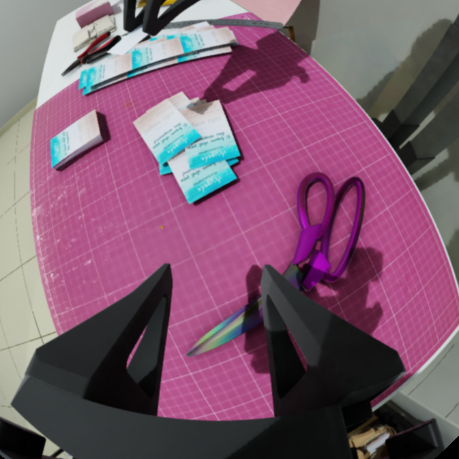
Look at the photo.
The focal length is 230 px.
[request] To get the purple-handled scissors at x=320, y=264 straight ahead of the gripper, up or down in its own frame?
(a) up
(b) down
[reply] b
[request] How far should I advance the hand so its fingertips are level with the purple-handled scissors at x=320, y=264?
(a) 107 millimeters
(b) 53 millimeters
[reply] b
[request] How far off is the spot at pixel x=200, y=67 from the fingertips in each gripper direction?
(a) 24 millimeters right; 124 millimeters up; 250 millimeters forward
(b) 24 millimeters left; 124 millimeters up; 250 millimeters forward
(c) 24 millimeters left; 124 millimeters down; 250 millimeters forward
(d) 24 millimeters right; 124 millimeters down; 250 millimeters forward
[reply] b
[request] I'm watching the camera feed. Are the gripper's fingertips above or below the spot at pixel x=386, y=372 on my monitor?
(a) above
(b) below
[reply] a
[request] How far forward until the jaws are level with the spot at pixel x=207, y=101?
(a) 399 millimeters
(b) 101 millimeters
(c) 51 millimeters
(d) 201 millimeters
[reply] d
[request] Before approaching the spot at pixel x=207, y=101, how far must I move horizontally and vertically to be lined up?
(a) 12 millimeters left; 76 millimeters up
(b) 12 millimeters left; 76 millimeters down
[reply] a
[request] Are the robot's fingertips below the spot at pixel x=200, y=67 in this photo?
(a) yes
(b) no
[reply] a
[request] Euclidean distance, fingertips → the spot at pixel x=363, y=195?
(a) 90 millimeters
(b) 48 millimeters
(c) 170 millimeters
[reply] c
